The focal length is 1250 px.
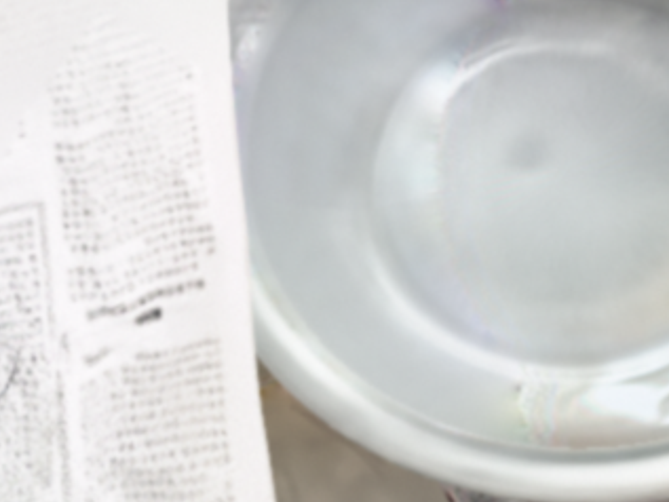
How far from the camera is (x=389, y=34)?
0.710m

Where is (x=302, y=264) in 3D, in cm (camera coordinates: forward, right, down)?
(66.0, -1.7, 0.7)

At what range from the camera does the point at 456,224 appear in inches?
26.89

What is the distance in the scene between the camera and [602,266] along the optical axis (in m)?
0.661

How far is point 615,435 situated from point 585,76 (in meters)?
0.203

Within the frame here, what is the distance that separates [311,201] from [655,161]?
0.603 ft

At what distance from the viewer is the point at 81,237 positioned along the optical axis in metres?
0.404

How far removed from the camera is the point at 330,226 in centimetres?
68.6

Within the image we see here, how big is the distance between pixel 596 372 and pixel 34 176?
1.133 ft

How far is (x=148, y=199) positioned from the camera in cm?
40.1

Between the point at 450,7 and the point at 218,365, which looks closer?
the point at 218,365

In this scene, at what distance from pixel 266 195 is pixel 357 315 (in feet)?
0.261

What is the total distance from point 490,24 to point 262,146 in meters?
0.155

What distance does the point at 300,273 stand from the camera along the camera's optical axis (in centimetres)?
65.4

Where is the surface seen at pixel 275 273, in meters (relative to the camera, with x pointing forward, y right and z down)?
(0.633, -0.030, 0.011)

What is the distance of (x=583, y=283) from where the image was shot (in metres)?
0.660

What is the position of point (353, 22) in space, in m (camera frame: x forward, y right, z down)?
(0.699, 0.011, -0.129)

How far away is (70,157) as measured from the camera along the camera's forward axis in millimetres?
412

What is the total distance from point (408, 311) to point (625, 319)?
0.370 ft
